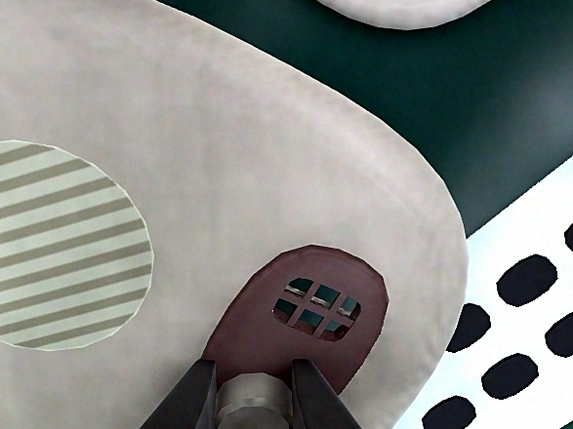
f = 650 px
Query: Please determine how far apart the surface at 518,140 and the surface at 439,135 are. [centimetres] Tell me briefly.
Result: The 3D distance between the surface at 518,140 and the surface at 439,135 comes to 2.1 cm.
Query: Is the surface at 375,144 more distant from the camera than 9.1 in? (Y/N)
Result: N
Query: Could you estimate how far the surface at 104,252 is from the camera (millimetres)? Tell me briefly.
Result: The estimated depth of the surface at 104,252 from the camera is 97 mm.
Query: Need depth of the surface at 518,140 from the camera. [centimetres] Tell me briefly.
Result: The camera is separated from the surface at 518,140 by 17.1 cm.
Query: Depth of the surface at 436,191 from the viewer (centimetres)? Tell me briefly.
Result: The surface at 436,191 appears at a camera distance of 9.9 cm.
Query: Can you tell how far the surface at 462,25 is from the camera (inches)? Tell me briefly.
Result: The z-distance from the camera to the surface at 462,25 is 6.2 in.
